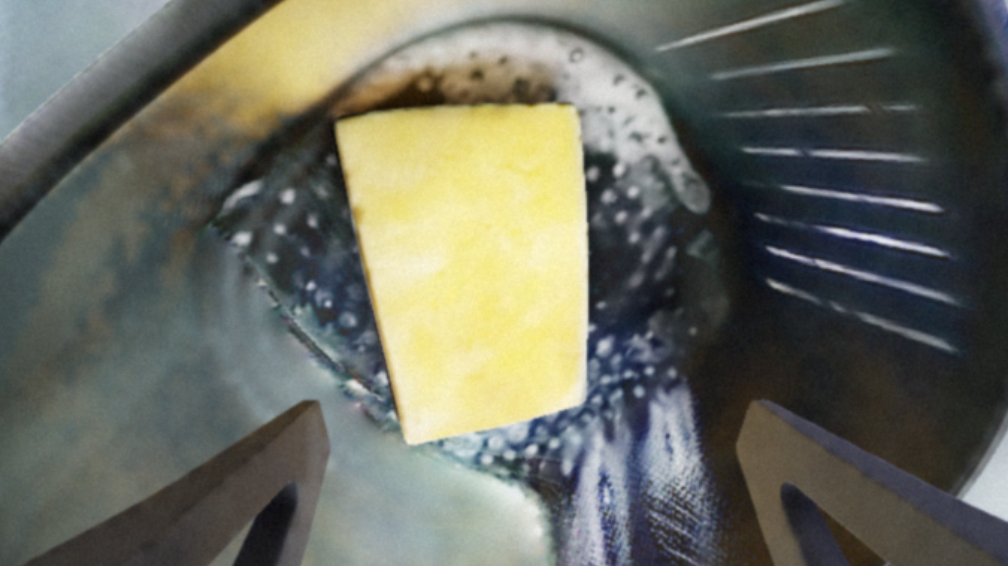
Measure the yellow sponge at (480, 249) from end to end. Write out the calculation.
True size ≈ 11.2 cm
Edges: (451, 104), (516, 422)
Size in the image = √((516 - 451)² + (422 - 104)²) = 325 px
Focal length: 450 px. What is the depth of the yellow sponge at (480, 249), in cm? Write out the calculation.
Depth = focal length × true size / size in the image = 450 × 11.2 / 325 = 15.5 cm
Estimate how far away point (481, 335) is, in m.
0.156
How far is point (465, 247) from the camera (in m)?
0.146
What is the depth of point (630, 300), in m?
0.202
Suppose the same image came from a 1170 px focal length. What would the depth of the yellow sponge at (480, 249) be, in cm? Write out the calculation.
Depth = focal length × true size / size in the image = 1170 × 11.2 / 325 = 40.3 cm
